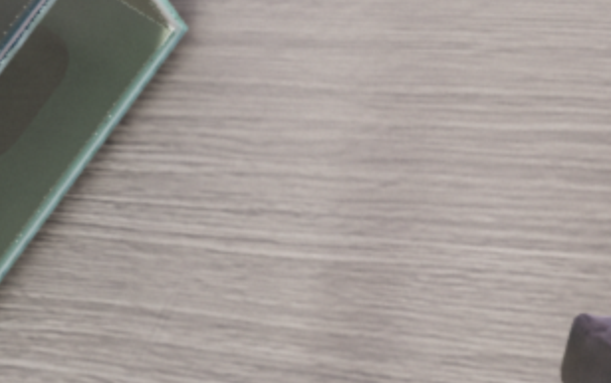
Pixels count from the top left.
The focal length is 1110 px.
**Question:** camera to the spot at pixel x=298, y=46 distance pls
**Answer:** It's roughly 404 mm from the lens.

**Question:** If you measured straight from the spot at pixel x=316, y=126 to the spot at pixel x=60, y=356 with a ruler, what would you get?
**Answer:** Best guess: 121 mm.

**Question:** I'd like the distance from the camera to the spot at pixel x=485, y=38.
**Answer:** Roughly 390 mm from the viewpoint.

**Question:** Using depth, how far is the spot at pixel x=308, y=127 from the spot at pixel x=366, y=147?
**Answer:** Just about 22 mm.

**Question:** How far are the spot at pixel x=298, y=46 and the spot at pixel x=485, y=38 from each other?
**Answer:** My estimate is 66 mm.

